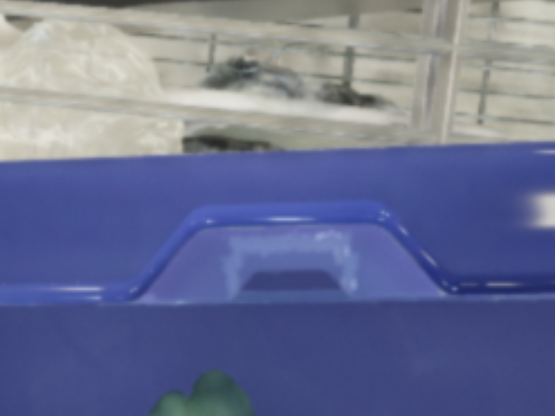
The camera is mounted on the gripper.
<question>Along the viewing direction, how far away is point (553, 225)?</question>
<answer>Around 0.074 metres</answer>
<question>Along the viewing direction, how far away is point (5, 351)?</question>
<answer>Around 0.199 metres</answer>
<question>Along the viewing direction, how far away is point (239, 367)?</question>
<answer>Around 0.198 metres</answer>
<question>Along the viewing direction, how far away is point (295, 136)?</question>
<answer>Around 0.725 metres</answer>
<question>Along the viewing direction, how far away is point (281, 109)?</question>
<answer>Around 0.675 metres</answer>
<question>Along the viewing direction, how far away is point (113, 257)?</question>
<answer>Around 0.074 metres</answer>
<question>Please report the distance between the lens and point (342, 315).</question>
<answer>Around 0.198 metres</answer>
